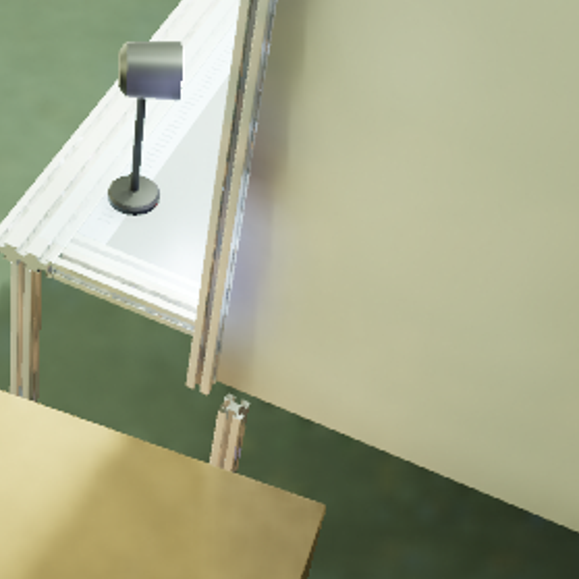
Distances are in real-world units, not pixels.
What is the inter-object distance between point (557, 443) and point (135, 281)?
531mm

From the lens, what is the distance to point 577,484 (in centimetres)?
170.5

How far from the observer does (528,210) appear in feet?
4.806

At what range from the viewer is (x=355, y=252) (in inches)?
62.70

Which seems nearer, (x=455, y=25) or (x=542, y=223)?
(x=455, y=25)

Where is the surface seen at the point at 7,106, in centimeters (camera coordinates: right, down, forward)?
(-60.8, -39.3, 314.9)

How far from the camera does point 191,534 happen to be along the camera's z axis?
1596mm

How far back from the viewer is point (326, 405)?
1783 mm

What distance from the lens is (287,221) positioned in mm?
1600

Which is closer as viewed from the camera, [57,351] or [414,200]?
[414,200]

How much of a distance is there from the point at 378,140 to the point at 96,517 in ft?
1.650

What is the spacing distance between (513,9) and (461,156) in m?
0.182

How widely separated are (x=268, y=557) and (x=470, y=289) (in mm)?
352

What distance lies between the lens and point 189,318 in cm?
178.8

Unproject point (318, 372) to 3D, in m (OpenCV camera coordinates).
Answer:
(0.033, 0.096, 1.748)

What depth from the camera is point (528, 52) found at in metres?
1.341
